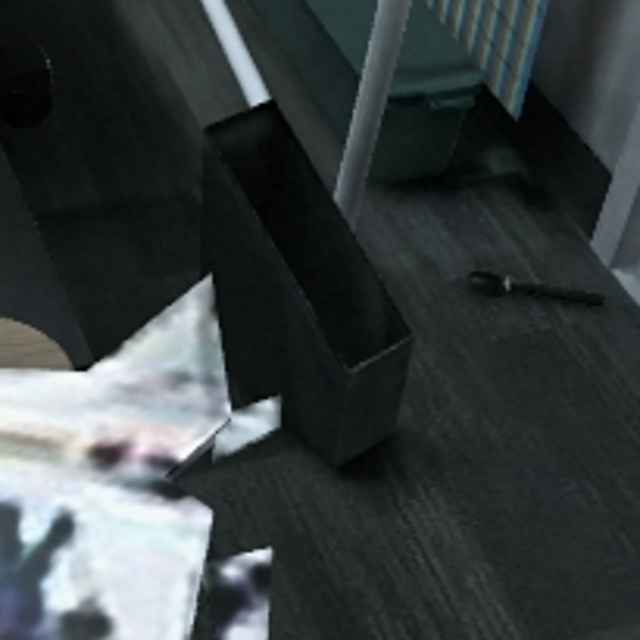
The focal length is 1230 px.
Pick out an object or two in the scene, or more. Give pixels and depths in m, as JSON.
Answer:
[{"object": "dark open-top container", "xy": [320, 310], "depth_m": 1.394}]

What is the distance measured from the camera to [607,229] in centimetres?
160.3

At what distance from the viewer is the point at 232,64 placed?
184.2cm

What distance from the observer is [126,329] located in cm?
146.2

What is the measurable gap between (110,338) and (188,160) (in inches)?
14.14

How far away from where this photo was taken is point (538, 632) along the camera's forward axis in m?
1.216

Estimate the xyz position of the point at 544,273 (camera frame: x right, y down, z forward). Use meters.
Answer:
(0.286, -0.058, 1.605)

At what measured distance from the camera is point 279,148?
1324mm

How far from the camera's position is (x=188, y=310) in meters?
0.456

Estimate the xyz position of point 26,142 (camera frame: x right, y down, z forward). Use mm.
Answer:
(-408, -246, 1704)

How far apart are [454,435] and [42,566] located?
1049 millimetres

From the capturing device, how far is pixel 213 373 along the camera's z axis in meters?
0.435

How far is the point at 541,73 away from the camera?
1.700 m

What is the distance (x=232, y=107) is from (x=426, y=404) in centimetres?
61.0
